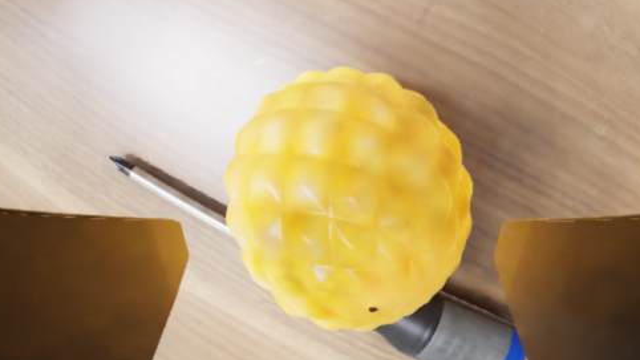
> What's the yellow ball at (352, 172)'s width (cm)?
8.1
